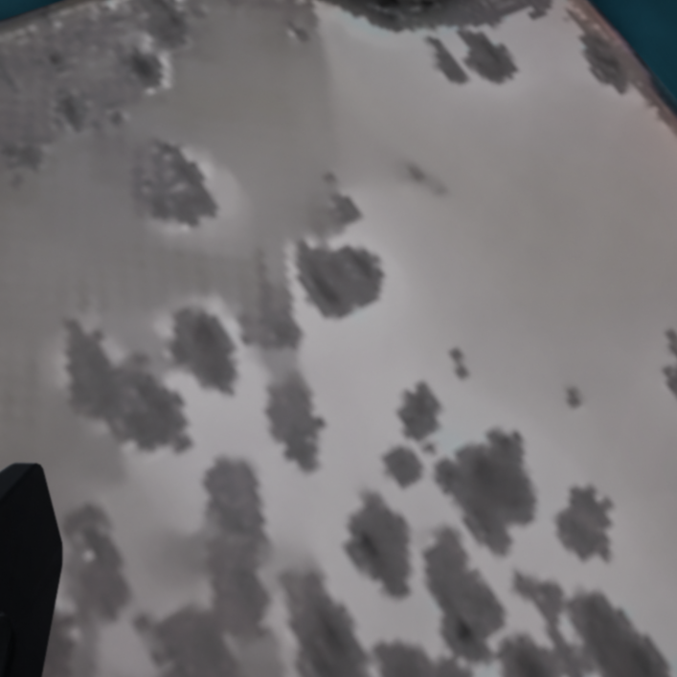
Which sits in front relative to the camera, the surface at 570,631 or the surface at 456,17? The surface at 570,631 is closest.
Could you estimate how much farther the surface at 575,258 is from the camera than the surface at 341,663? That's about 4.4 cm.
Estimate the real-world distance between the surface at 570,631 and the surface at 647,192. Roughly 10.6 cm.
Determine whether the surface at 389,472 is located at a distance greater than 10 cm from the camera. yes
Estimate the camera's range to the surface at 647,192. The camera is 21.3 cm from the surface at 647,192.
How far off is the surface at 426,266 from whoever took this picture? The depth is 19.3 cm.
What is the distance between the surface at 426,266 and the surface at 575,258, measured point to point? 3.6 cm or so.
